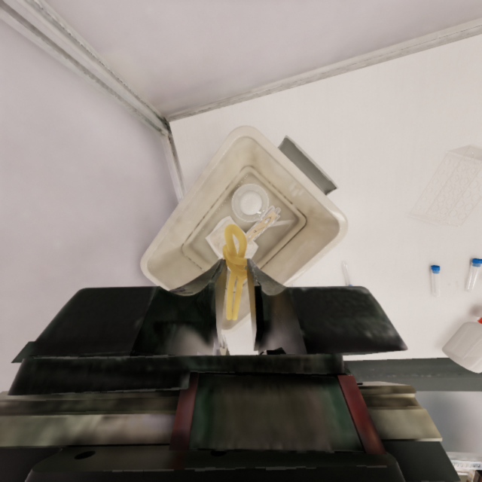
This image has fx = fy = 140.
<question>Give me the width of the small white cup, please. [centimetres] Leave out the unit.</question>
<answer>4.2</answer>
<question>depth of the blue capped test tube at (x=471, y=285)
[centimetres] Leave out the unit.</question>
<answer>32.9</answer>
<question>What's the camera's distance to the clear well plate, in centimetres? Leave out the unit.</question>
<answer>25.3</answer>
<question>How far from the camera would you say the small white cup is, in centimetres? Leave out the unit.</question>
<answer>24.5</answer>
